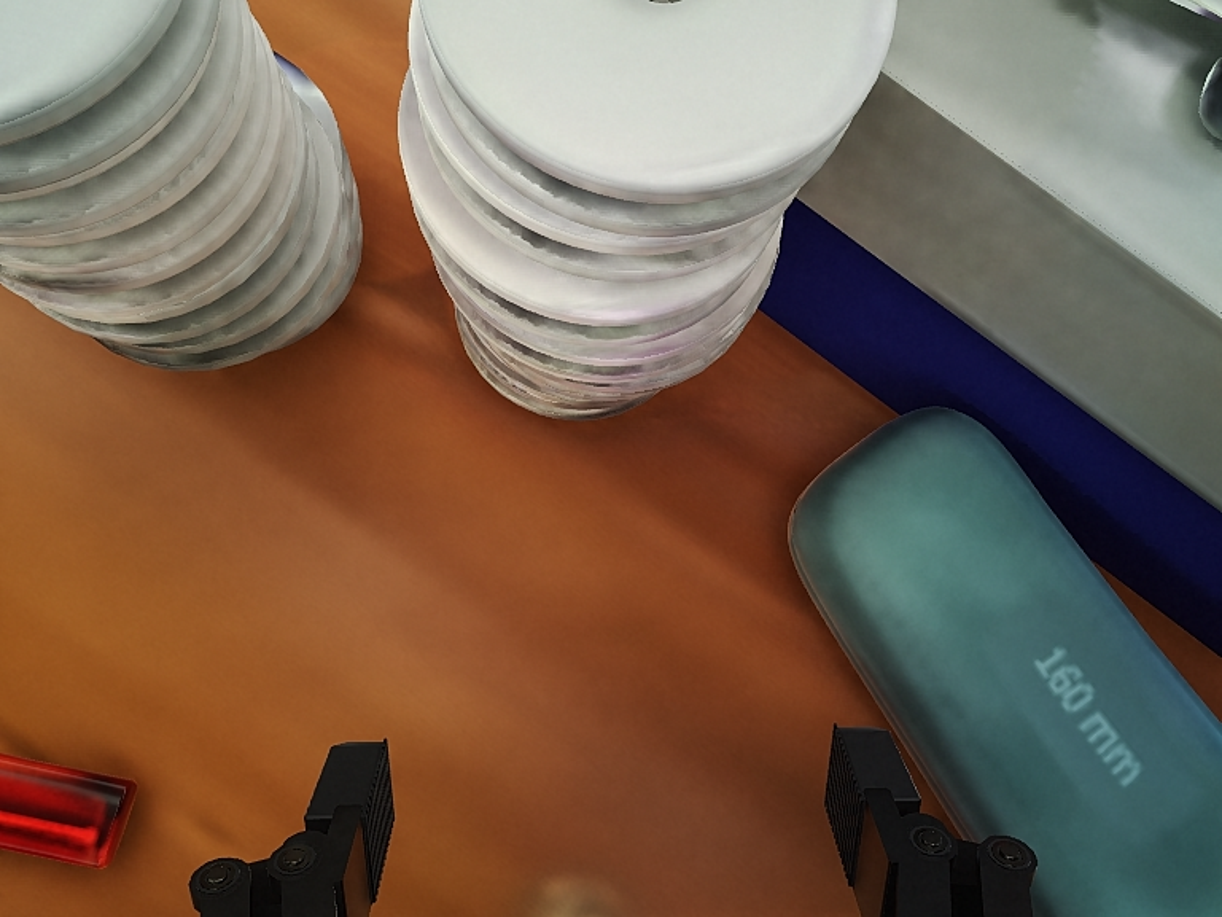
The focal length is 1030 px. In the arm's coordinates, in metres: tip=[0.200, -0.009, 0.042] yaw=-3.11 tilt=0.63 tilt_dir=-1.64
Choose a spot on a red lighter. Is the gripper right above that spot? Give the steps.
Red lighter: pixel (35, 795)
Spot straight below the gripper: (577, 729)
Gap right in the image ≈ -0.130 m
Gap up in the image ≈ -0.011 m
Image right, in the arm's axes = (cos(yaw), sin(yaw)) = (cos(-3.11), sin(-3.11)) = (-1.000, -0.032)
Image up, in the arm's axes = (-sin(yaw), cos(yaw)) = (0.032, -1.000)
Move = gap right × image right + gap up × image up = -0.130 × (-1.000, -0.032) + (-0.011) × (0.032, -1.000) = (0.130, 0.015) m
Goal = tip + move = (0.200, -0.009) + (0.130, 0.015) = (0.330, 0.006) m
Distance to move = √(0.130² + 0.015²) = 0.131 m
Lined up (within 0.02 m)? 0.131 ≥ 0.02, so no
